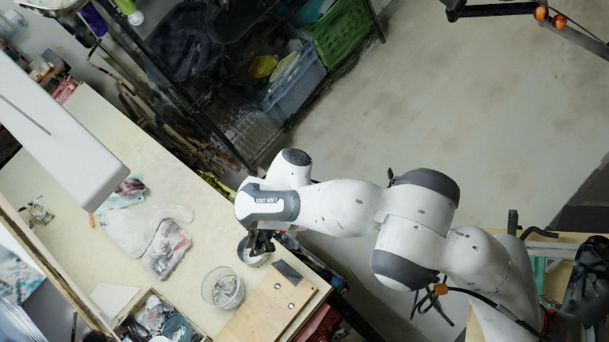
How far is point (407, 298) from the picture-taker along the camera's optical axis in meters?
2.733

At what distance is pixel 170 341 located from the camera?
1.655 meters

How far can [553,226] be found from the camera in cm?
266.2

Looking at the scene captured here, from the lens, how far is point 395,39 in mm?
3306

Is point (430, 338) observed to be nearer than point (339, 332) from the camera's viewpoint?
No

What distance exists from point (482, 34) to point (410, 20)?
0.345m

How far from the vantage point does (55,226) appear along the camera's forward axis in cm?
226.3

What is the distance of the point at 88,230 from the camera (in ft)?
7.258

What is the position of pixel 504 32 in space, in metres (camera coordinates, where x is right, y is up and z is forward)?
(0.850, 0.591, 3.117)

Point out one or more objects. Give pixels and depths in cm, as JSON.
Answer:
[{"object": "wooden board", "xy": [281, 286], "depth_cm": 188.2}, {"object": "clear tub", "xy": [223, 290], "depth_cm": 193.2}]

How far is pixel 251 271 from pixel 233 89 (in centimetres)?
125.1

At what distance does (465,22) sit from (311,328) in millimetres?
1842

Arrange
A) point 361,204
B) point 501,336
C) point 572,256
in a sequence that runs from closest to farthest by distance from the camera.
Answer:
1. point 361,204
2. point 501,336
3. point 572,256

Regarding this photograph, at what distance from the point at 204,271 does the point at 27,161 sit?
0.834 meters

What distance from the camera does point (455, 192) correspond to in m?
1.255

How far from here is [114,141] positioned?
2340 millimetres

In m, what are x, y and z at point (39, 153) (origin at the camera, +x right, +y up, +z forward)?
(-0.423, 0.028, 1.172)

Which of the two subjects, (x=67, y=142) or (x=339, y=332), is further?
(x=339, y=332)
